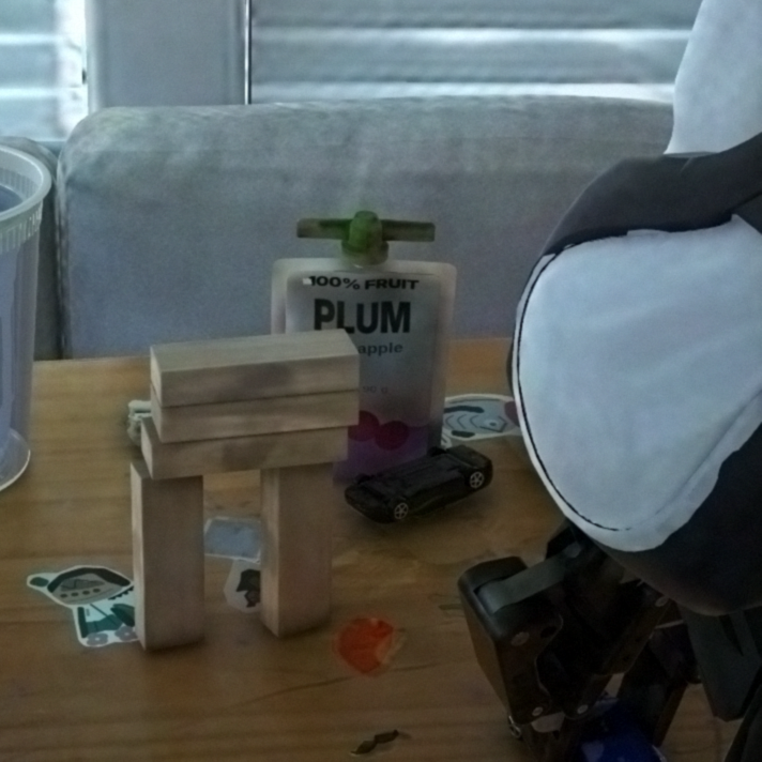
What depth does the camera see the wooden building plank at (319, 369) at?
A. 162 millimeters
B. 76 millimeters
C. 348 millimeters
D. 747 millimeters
D. 747 millimeters
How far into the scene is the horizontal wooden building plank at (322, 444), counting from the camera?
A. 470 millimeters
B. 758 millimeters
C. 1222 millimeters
B. 758 millimeters
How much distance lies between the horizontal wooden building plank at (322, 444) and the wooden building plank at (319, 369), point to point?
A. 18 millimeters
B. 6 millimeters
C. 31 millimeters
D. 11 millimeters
C. 31 millimeters
